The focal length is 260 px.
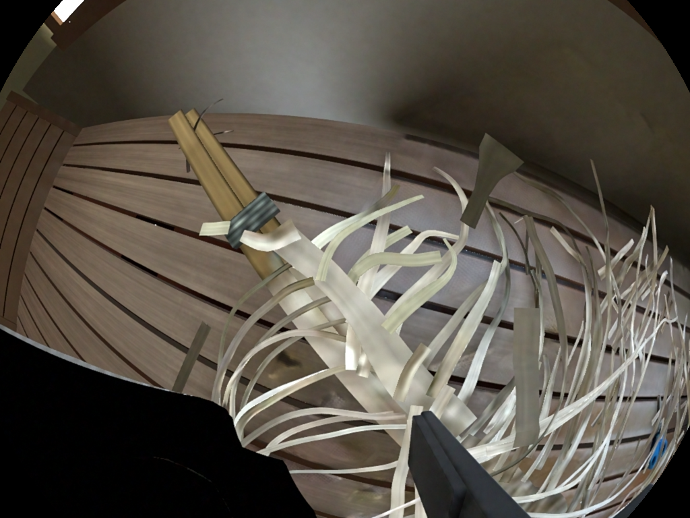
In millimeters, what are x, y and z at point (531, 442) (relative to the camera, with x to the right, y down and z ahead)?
(85, 84, 78)

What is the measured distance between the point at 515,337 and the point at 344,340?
0.097 meters

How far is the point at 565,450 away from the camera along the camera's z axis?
13.1 cm

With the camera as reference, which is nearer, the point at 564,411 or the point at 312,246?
the point at 564,411

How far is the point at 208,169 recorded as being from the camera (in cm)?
19.1

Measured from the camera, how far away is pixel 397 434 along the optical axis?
0.488 ft

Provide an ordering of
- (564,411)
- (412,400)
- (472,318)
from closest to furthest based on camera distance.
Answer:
(564,411)
(412,400)
(472,318)

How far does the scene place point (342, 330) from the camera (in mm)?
165

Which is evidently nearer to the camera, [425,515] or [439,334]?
[425,515]

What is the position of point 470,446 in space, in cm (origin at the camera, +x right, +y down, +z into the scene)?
(9.0, 13.4, 14.1)

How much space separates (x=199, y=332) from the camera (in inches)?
4.95

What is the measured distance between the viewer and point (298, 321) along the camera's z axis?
0.545 feet

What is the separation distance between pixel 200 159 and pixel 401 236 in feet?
0.593

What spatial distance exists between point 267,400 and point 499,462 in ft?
0.599

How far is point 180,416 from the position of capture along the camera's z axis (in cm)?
1.3

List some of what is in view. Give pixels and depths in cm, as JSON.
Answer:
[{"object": "cream straw-like strips", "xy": [301, 265], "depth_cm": 16.1}]

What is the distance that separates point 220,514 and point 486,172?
16.6 centimetres

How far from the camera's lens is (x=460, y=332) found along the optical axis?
0.489 feet
